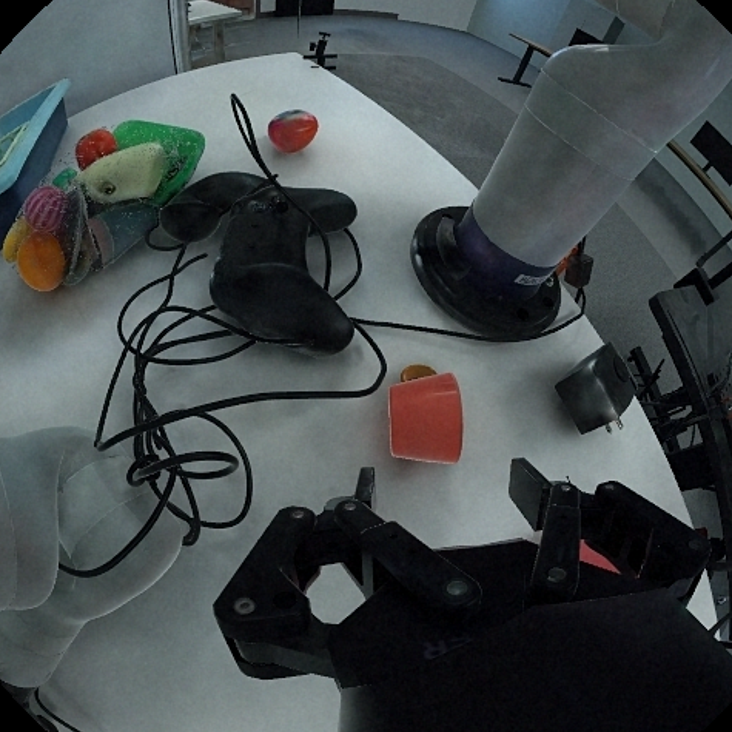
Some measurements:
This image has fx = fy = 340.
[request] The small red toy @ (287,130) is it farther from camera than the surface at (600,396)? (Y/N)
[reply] Y
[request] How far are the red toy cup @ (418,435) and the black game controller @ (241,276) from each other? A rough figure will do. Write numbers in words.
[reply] fifteen centimetres
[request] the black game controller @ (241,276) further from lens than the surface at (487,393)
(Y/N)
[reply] N
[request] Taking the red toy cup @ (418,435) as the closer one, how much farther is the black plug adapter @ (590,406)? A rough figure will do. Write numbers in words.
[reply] four centimetres
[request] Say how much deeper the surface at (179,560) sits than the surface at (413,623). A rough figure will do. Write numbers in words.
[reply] eleven centimetres
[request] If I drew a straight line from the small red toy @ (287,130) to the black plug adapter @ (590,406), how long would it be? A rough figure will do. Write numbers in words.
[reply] forty centimetres
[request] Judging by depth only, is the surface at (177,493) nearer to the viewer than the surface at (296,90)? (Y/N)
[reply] Y
